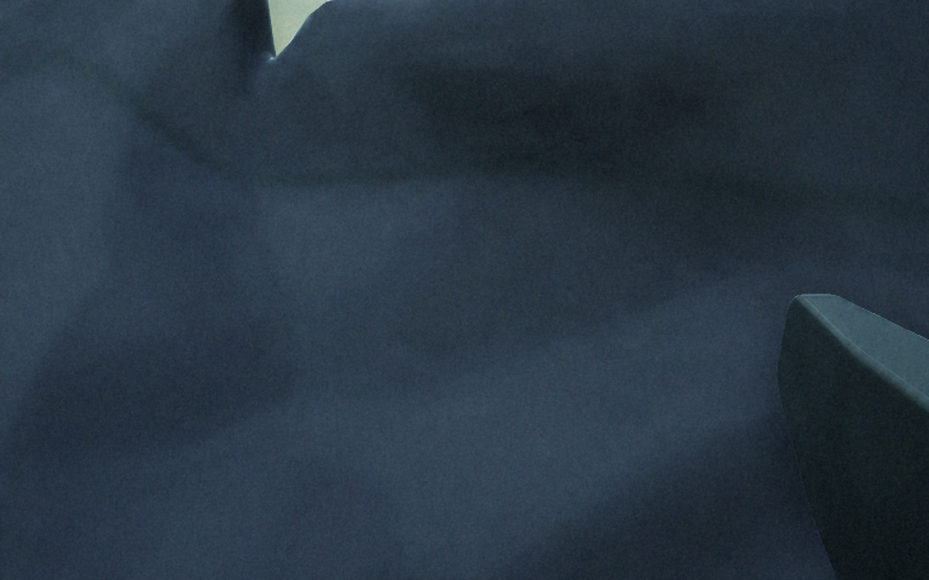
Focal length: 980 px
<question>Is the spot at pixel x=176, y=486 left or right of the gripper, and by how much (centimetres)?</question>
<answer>2.3 to the left</answer>
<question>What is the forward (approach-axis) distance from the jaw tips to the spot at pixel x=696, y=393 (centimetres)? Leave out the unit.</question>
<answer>1.8</answer>
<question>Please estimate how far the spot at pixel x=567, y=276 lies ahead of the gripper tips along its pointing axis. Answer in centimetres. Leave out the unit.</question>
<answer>3.2</answer>
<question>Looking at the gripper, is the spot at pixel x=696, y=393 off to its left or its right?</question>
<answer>right</answer>
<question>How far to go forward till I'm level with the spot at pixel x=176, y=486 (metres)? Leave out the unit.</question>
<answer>0.007</answer>
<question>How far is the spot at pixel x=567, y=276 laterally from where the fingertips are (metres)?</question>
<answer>0.025 to the right</answer>
